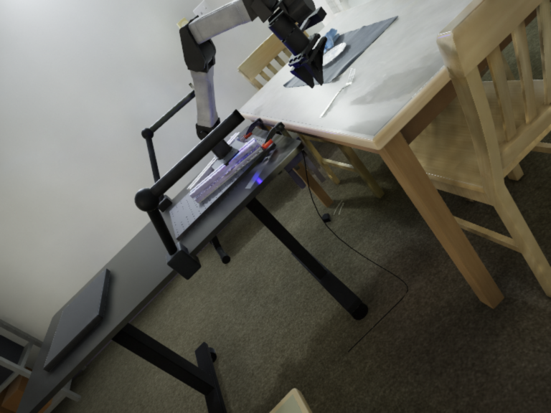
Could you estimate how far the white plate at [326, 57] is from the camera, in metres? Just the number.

1.41

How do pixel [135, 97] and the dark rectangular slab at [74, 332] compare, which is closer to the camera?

dark rectangular slab at [74, 332]

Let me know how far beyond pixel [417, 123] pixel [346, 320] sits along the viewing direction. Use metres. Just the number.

0.63

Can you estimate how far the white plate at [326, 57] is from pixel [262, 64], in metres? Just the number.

0.62

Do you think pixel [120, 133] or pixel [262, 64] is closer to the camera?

pixel [262, 64]

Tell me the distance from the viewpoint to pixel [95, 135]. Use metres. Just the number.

2.41

